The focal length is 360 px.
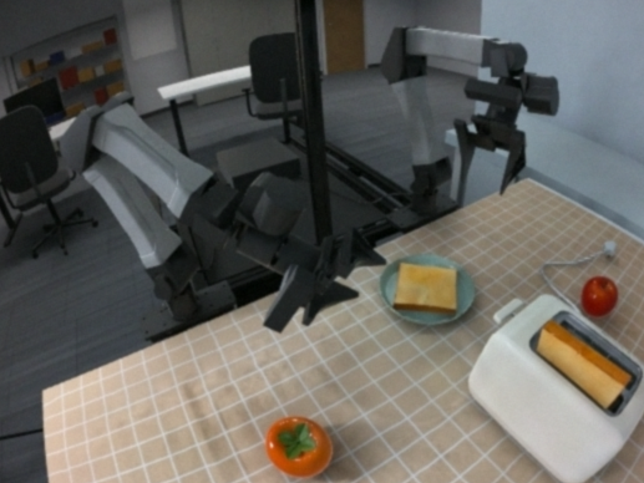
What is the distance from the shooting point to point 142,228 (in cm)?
52.1

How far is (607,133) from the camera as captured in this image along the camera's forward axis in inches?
43.70

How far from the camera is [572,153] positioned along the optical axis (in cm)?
107.7

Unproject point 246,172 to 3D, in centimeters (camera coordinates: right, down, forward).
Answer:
(-23.8, -21.3, 108.1)

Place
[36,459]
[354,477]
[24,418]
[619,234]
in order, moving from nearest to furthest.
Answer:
1. [354,477]
2. [619,234]
3. [36,459]
4. [24,418]

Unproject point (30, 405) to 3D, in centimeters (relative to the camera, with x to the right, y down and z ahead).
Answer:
(-145.3, 79.7, 122.1)

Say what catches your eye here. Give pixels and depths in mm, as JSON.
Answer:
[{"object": "red apple", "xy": [596, 289], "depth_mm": 513}, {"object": "white toaster", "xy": [556, 428], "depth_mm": 304}, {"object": "light blue-green plate", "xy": [462, 281], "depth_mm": 659}, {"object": "white power cord", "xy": [607, 245], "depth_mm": 647}, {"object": "toasted bread slice", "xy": [556, 344], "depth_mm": 308}, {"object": "orange persimmon", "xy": [294, 446], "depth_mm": 397}]

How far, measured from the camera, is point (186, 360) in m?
0.57

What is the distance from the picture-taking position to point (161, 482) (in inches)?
15.56

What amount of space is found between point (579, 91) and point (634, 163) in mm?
394

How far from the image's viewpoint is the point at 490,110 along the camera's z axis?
1.788 ft

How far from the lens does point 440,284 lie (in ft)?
2.10

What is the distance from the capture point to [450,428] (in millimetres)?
433

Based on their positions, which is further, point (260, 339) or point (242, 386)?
point (260, 339)

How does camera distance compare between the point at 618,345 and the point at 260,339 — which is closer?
the point at 618,345

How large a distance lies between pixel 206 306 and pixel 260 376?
195 millimetres

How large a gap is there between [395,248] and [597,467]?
587mm

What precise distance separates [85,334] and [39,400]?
458mm
